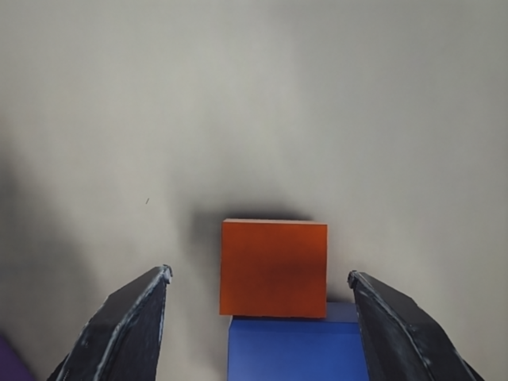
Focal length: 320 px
**Question:** Give me the in-plane correction for aiming the gripper at the orange block at (297, 255).
**Answer:** 11 millimeters to the right / 0 millimeters up

**Question:** Give me the in-plane correction for aiming the gripper at point (381, 9).
1) 42 millimeters to the left / 64 millimeters down
2) 42 millimeters to the right / 64 millimeters up
3) 42 millimeters to the left / 64 millimeters up
4) 42 millimeters to the right / 64 millimeters down
**Answer:** 2) 42 millimeters to the right / 64 millimeters up

**Question:** Give me the in-plane correction for aiming the gripper at point (290, 211).
**Answer:** 10 millimeters to the right / 3 millimeters up

**Question:** how far do the fingers have to go forward to get to point (381, 9)
1) 289 millimeters
2) 132 millimeters
3) 60 millimeters
**Answer:** 3) 60 millimeters

